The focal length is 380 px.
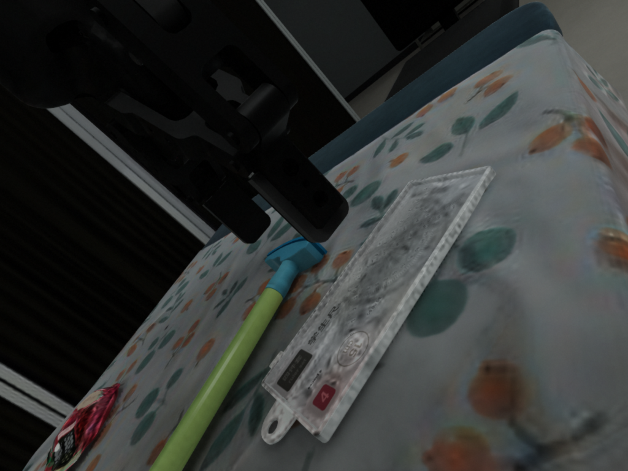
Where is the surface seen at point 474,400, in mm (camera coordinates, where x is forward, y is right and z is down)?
(135, 58, 59)

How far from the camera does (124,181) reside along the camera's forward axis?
37.29 inches

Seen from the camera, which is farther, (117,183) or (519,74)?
(117,183)

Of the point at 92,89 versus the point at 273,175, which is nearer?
the point at 273,175

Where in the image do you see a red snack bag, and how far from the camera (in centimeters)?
[67, 438], 42.4 centimeters

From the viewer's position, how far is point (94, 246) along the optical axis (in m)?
0.90

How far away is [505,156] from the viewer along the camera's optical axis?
0.762 ft

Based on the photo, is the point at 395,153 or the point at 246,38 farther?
the point at 395,153

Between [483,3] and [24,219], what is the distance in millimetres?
1523

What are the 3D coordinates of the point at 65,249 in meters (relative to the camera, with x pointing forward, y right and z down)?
(0.878, -0.578, 0.032)

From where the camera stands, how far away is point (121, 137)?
17.3cm

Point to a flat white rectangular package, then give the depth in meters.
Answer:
[360, 320], 0.206 meters

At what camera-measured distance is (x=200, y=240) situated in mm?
1022

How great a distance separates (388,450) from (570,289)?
0.300 feet

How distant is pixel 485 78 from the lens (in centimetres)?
34.5

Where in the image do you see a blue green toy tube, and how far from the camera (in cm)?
[278,259], 34.6 cm

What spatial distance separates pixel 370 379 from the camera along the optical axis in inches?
7.07

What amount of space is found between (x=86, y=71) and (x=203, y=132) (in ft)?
0.22

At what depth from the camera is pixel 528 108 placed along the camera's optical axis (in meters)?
0.25
